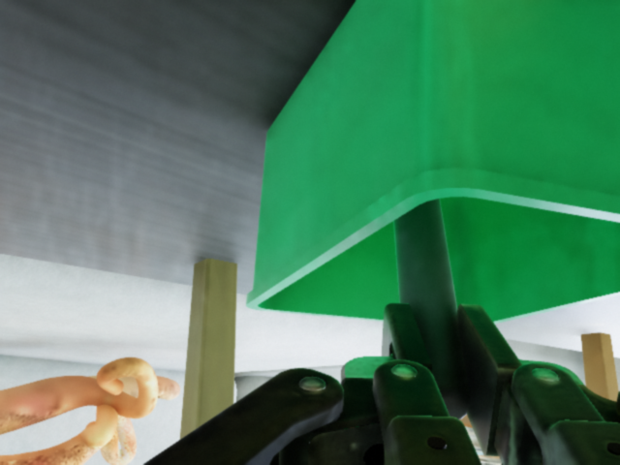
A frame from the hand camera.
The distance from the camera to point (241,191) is 0.325 m.
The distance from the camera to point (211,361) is 0.437 m.
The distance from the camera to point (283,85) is 0.223 m.
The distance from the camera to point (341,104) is 0.170 m.
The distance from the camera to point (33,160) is 0.293 m.
